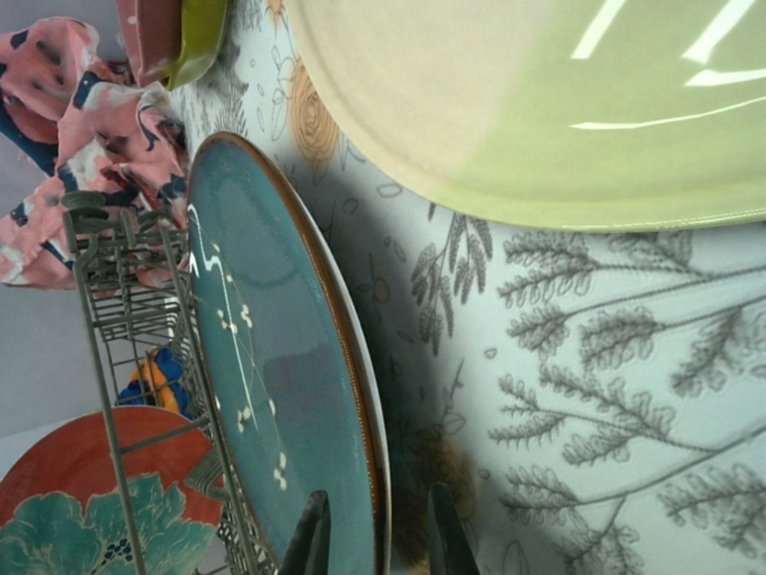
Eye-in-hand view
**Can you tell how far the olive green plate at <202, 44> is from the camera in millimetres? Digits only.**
208

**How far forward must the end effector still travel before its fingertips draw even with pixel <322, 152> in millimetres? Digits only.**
83

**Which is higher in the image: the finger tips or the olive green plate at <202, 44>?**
the olive green plate at <202, 44>

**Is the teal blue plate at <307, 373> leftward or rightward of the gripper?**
left

